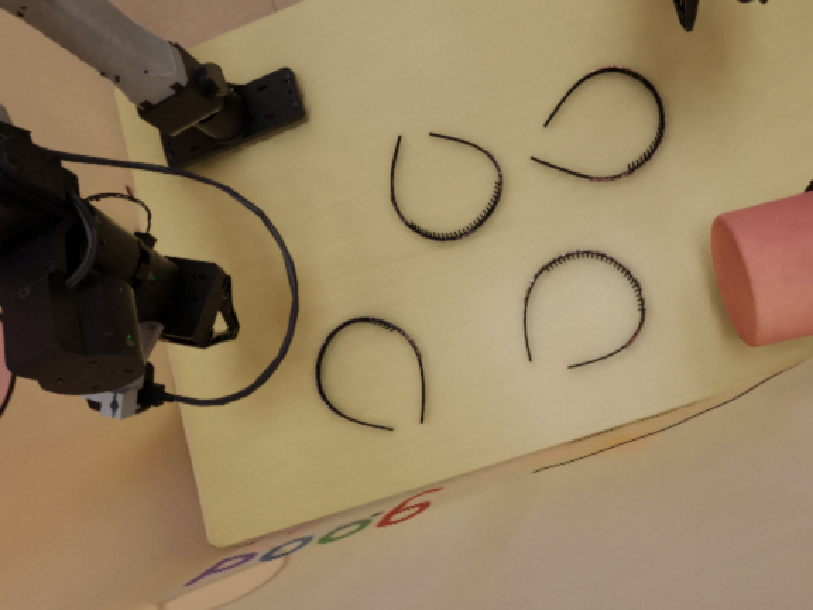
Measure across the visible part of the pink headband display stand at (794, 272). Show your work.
Real span ~ 11.4 cm
Opposite edges: (776, 200), (810, 335)
Span in the image = sqrt((810 - 776)**2 + (335 - 200)**2) = 139 px
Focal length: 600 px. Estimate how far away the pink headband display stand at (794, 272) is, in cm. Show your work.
Depth = focal length * real span / span in the image = 600 * 11.4 / 139 = 49.2 cm
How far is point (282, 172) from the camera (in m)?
0.780
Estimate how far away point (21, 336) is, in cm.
34.4
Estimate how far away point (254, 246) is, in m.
0.778
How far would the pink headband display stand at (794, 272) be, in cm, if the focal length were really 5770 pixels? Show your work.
Depth = focal length * real span / span in the image = 5770 * 11.4 / 139 = 473.2 cm
